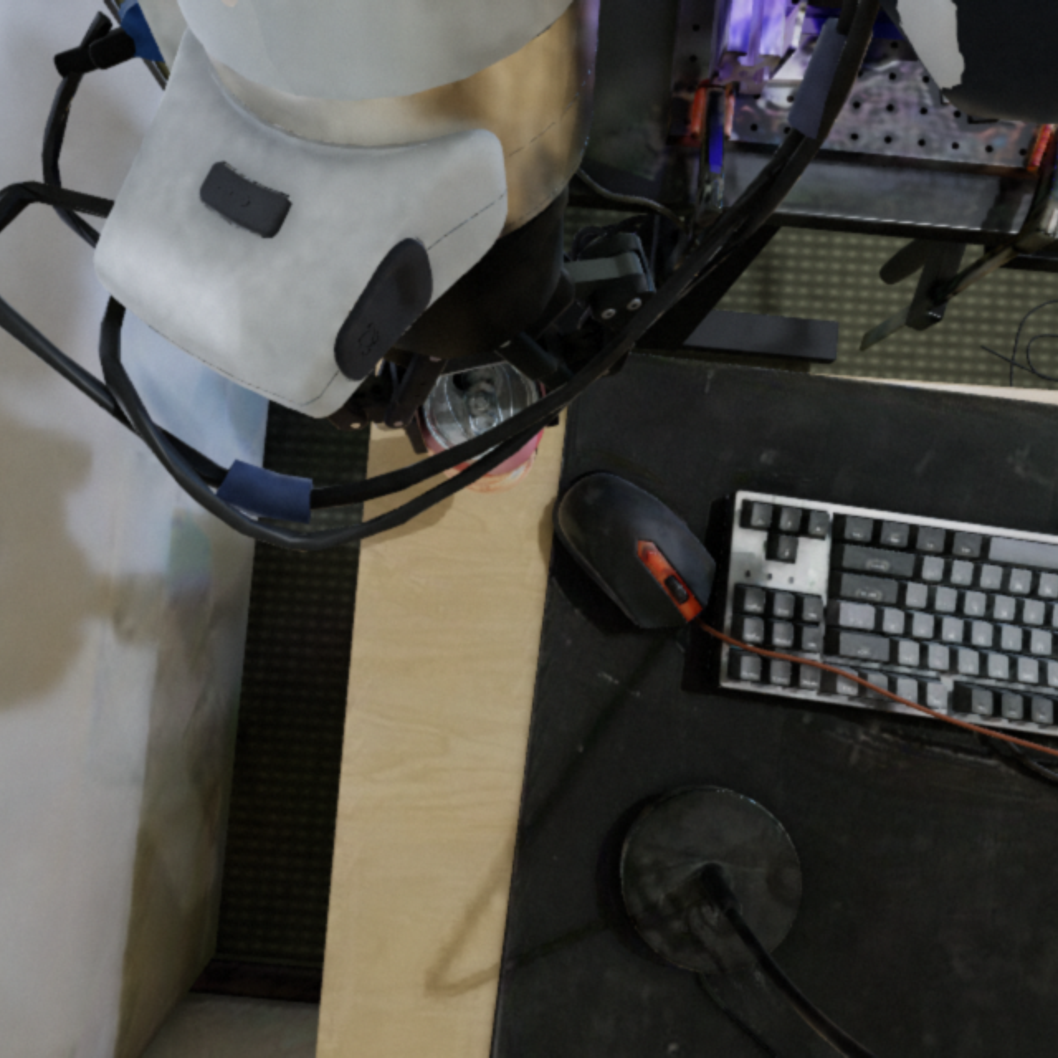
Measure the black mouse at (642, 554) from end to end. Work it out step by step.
Actual span ~ 12.2 cm
Edge pixels: (572, 480), (699, 615)
Apparent span = sqrt((699 - 572)**2 + (615 - 480)**2) = 185 px
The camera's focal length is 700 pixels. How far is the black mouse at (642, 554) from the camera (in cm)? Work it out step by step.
Depth = focal length * actual span / apparent span = 700 * 12.2 / 185 = 46.2 cm
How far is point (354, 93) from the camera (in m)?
0.127
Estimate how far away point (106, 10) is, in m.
0.695
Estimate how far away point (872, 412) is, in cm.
49.3
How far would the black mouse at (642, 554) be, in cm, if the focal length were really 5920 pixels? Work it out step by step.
Depth = focal length * actual span / apparent span = 5920 * 12.2 / 185 = 390.4 cm
